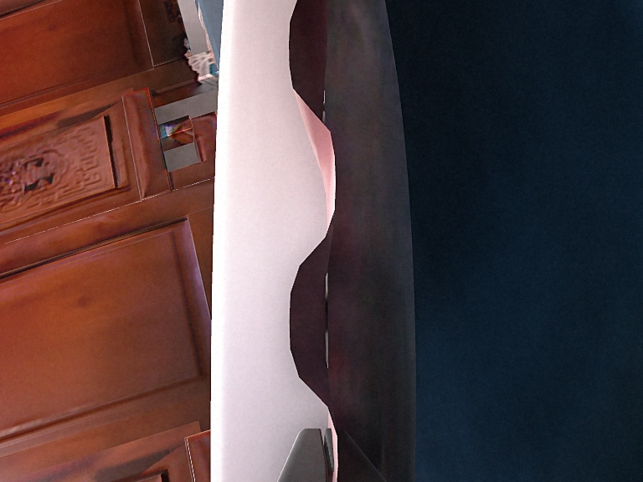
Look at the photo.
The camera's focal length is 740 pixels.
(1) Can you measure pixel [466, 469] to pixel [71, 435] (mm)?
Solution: around 460 millimeters
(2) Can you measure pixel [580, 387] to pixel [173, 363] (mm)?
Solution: around 525 millimeters
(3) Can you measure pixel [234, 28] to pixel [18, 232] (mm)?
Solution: around 733 millimeters
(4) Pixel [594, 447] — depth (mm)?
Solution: around 236 millimeters
